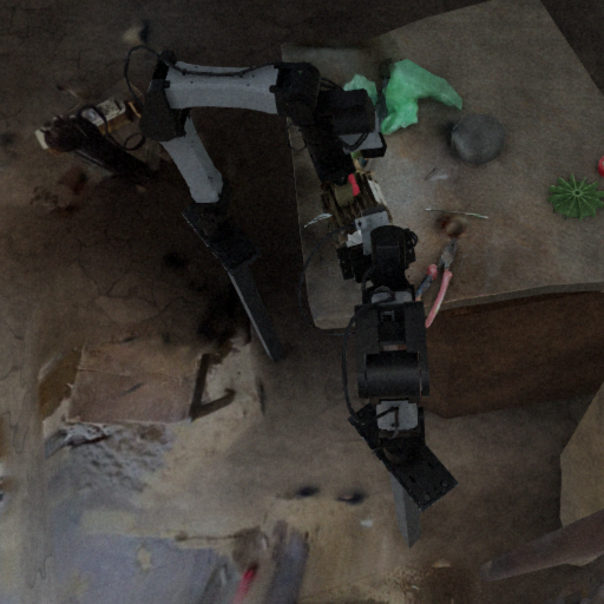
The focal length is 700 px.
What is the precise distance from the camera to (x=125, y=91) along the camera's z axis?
2.664m

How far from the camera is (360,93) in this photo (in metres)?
1.116

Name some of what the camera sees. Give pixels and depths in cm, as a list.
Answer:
- brown pole (538, 551): 120.3 cm
- green plastic bag (411, 78): 160.2 cm
- pliers (446, 255): 140.4 cm
- green impeller (580, 196): 141.3 cm

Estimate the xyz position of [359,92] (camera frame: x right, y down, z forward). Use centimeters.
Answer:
(9.2, -33.5, 111.8)

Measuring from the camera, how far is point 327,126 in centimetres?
116.4

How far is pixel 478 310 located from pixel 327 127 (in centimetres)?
48.9

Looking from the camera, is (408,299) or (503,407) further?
(503,407)

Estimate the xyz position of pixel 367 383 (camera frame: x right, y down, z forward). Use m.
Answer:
(0.083, 0.104, 0.885)

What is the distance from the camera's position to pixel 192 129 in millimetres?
1255

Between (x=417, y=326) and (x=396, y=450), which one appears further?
(x=396, y=450)

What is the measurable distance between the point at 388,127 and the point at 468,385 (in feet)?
2.138

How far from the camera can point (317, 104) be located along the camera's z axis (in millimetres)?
1134

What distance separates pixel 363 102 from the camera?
1.109 m

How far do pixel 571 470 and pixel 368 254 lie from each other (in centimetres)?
96.5

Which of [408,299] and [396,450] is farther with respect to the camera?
[396,450]

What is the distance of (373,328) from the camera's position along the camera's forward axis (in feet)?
2.959

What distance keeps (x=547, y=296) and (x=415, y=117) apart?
0.509 metres

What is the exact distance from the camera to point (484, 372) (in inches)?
65.39
